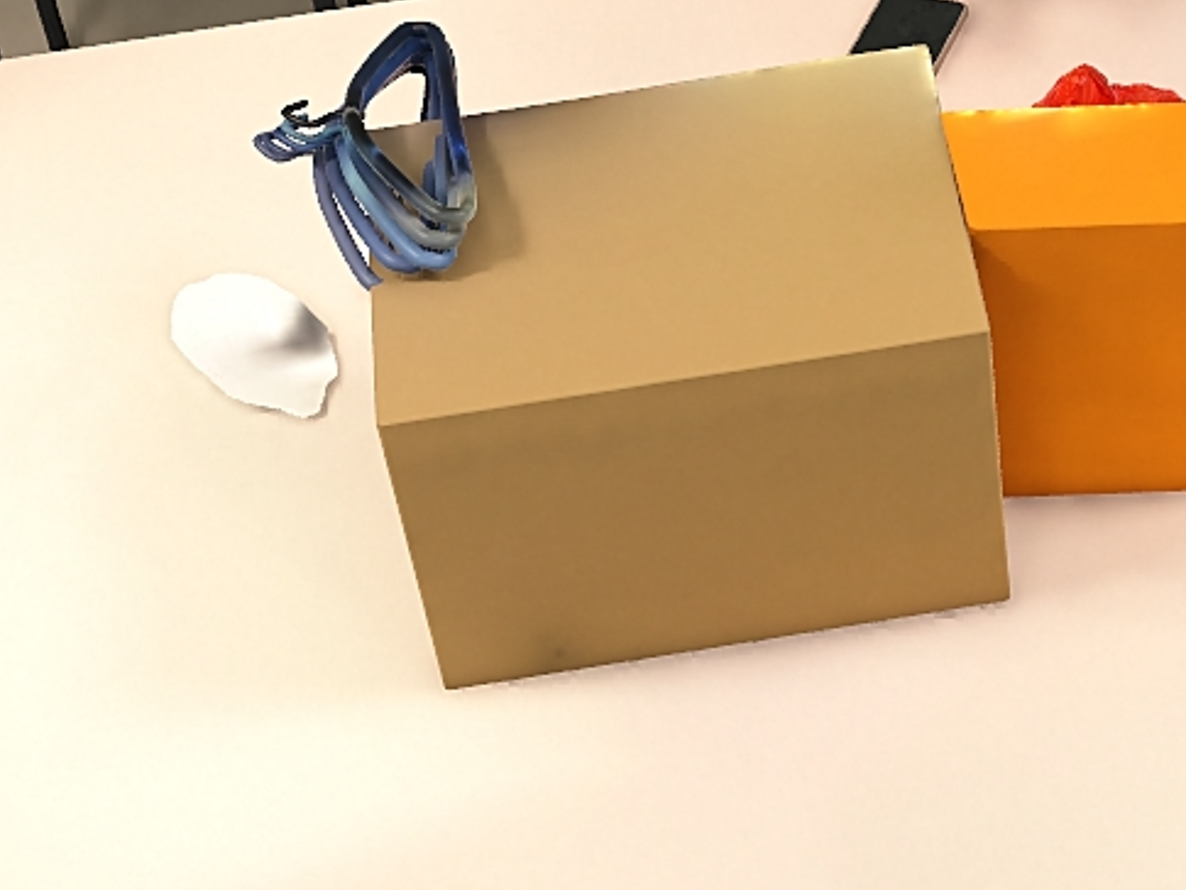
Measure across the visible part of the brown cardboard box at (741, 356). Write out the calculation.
Actual size: about 40.2 cm
Edge pixels: (376, 415), (987, 317)
Size in the image = sqrt((987 - 376)^2 + (415 - 317)^2) = 619 px
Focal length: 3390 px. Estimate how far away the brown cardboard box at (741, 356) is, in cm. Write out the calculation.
Distance = focal length * actual size / size in the image = 3390 * 40.2 / 619 = 220.2 cm
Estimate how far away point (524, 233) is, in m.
2.31
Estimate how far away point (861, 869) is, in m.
2.24
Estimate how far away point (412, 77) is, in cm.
286.7
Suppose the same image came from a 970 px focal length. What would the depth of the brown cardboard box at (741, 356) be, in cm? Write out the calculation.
Distance = focal length * actual size / size in the image = 970 * 40.2 / 619 = 63.0 cm
